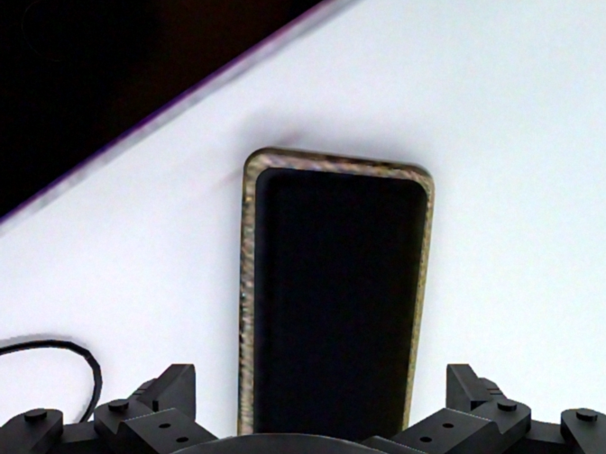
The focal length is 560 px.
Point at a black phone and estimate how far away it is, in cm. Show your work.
Location: (317, 254)
Opposite edges: (239, 289), (424, 297)
Size in the image = √((424 - 239)² + (297 - 289)²) = 185 px
Actual size ≈ 7.4 cm
Depth = focal length × actual size / size in the image = 560 × 7.4 / 185 = 22.4 cm
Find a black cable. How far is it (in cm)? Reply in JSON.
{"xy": [63, 344], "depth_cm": 24.3}
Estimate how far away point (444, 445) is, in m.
0.112
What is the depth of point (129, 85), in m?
0.542
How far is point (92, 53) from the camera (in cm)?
52.2
